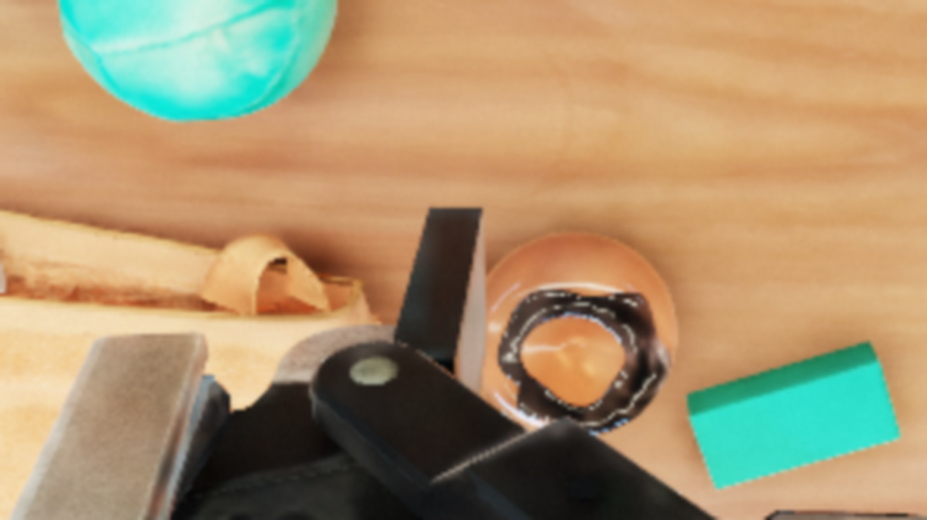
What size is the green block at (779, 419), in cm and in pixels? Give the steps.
Actual size ≈ 6.0 cm
Opposite edges: (697, 443), (888, 388)
Size in pixels = √((888 - 697)² + (443 - 388)²) = 199 px
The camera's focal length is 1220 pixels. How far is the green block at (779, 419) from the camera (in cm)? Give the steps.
Depth = focal length × actual size / size in pixels = 1220 × 6.0 / 199 = 36.8 cm
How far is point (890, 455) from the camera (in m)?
0.39
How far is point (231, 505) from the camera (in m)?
0.11
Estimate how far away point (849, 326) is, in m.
0.37
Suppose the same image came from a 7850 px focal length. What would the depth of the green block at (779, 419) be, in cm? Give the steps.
Depth = focal length × actual size / size in pixels = 7850 × 6.0 / 199 = 236.7 cm
